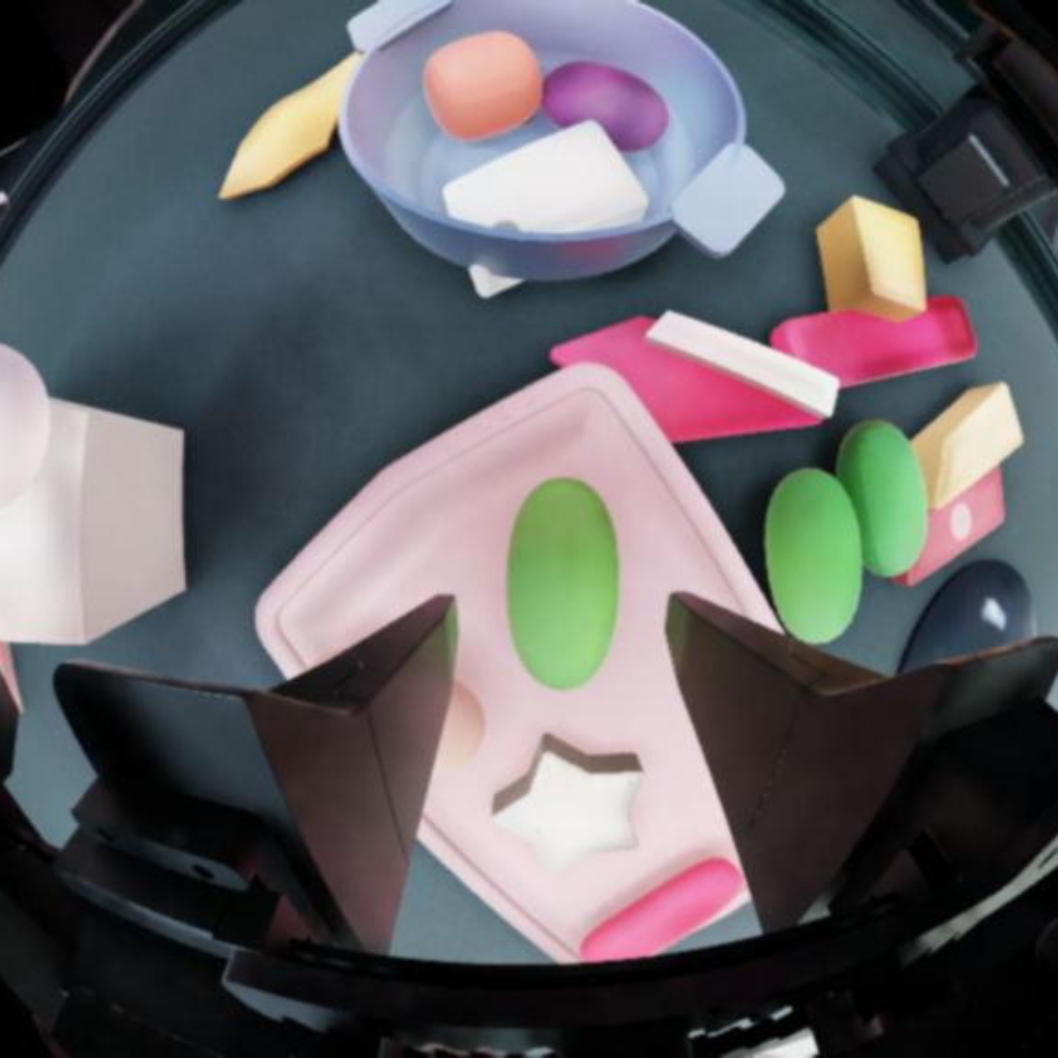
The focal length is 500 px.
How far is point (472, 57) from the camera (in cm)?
10.7
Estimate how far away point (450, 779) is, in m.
0.160
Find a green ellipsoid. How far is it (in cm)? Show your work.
Pixel: (540, 583)
Edges: (562, 477), (562, 690)
Apparent size = 690 − 477 = 213 px
Actual size ≈ 6.0 cm
Distance = focal length × actual size ÷ apparent size = 500 × 6.0 ÷ 213 = 14.1 cm
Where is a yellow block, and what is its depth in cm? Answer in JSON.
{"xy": [957, 438], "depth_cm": 13.7}
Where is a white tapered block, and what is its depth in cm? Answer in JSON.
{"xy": [4, 469], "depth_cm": 6.5}
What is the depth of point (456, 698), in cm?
13.5
